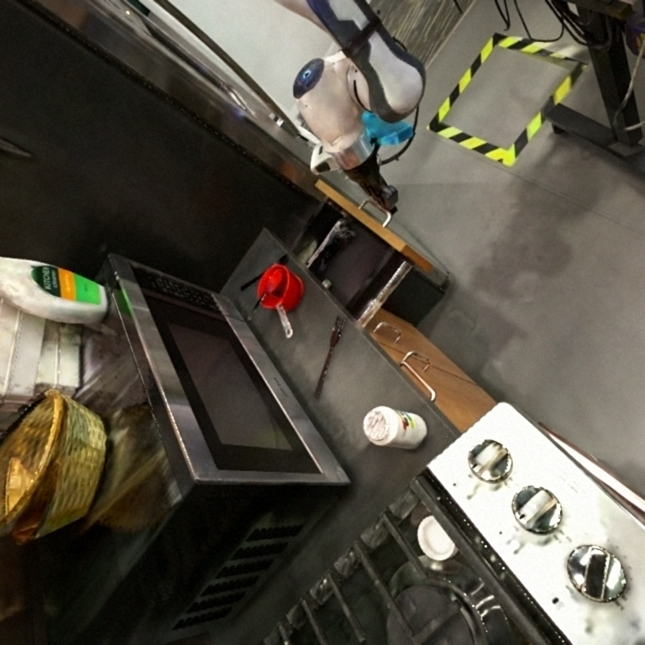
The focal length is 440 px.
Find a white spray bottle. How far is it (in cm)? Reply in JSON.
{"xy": [38, 283], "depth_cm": 69.4}
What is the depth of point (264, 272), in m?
1.021
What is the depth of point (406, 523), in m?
0.580
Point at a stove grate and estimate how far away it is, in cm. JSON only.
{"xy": [422, 491], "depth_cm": 53.6}
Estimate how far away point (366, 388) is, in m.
0.752
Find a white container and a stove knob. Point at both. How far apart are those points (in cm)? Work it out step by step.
White container: pixel (398, 423), depth ≈ 59.8 cm
Stove knob: pixel (602, 568), depth ≈ 41.1 cm
Difference in the image plane ≈ 18.3 cm
Depth difference = 59.8 - 41.1 = 18.7 cm
Total distance = √(difference in the image plane² + depth difference²) = √(18.3² + 18.7²) = 26.2 cm
